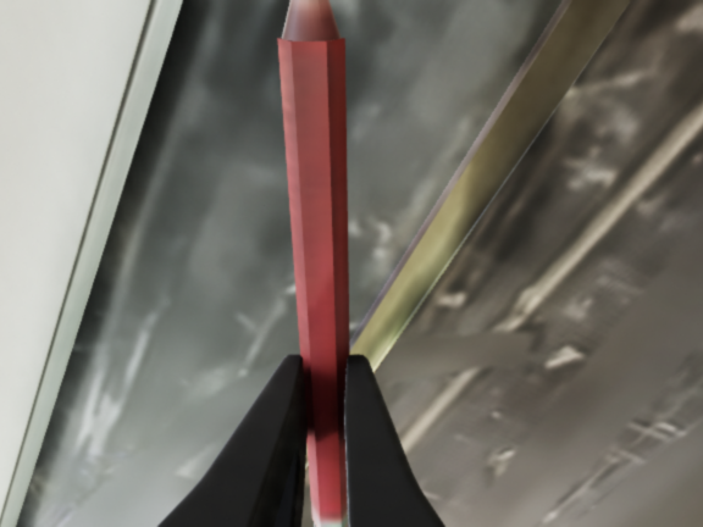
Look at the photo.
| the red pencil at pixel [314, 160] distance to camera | 69 mm |
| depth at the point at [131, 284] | 136 mm |
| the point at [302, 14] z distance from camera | 62 mm |
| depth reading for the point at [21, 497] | 168 mm |
